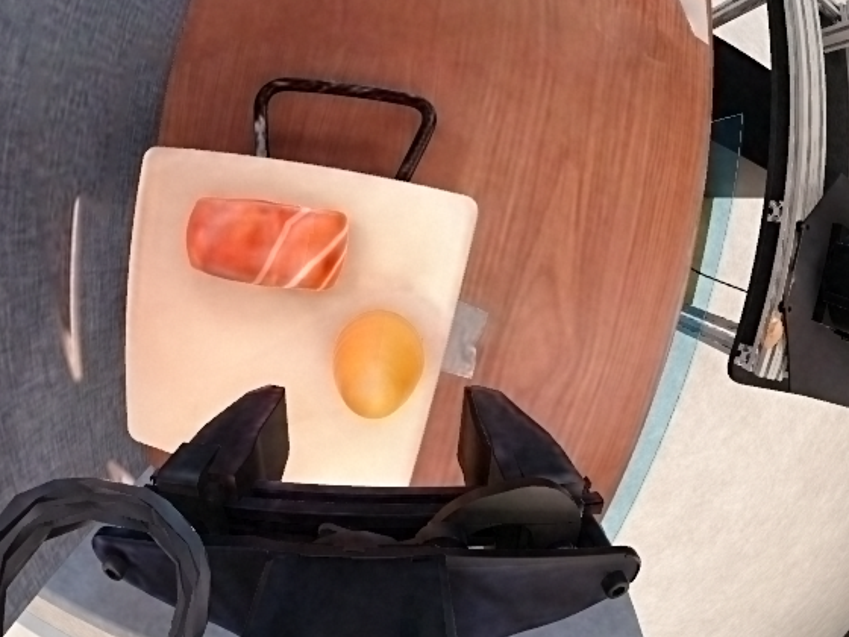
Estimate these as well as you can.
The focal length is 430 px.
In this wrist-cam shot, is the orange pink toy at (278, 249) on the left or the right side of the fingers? Left.
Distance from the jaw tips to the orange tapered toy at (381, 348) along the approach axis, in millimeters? Approx. 18mm.
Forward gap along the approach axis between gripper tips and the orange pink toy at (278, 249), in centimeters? Approx. 2.5cm.
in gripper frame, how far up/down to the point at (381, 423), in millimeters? 26mm down.
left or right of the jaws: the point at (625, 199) Right.
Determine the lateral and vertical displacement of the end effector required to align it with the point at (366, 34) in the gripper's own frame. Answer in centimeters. 1.2cm left and 18.0cm up.
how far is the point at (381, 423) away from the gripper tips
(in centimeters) Approx. 5.7cm.
